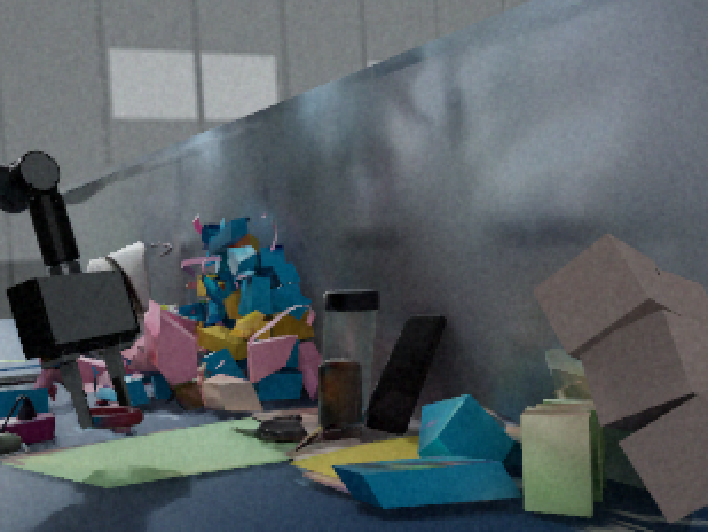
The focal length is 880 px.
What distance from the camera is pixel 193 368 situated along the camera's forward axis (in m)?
1.386

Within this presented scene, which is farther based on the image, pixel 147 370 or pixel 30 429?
pixel 147 370

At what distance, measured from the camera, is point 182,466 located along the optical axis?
99.1 centimetres

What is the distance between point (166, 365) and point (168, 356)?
0.58 inches

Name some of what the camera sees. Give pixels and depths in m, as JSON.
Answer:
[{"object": "blue package", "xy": [392, 487], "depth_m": 0.811}, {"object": "pale green sheet", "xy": [177, 459], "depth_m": 1.024}, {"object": "clear container", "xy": [347, 356], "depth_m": 1.114}]

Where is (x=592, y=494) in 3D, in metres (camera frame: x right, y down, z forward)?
(0.212, 0.204, 0.797)

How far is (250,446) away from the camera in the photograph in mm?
1082

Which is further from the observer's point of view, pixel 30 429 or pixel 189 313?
pixel 189 313

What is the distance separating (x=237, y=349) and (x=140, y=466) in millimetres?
416

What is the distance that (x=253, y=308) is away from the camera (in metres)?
1.392

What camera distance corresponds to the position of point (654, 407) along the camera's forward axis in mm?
626

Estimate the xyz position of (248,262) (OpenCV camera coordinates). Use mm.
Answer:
(-172, -5, 1426)

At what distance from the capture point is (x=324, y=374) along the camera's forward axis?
1130mm

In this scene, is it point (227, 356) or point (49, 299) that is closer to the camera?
point (49, 299)

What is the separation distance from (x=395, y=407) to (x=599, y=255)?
0.497m

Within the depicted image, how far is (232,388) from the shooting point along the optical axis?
1.282 meters

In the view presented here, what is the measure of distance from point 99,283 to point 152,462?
0.721ft

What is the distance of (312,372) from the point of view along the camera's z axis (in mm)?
1376
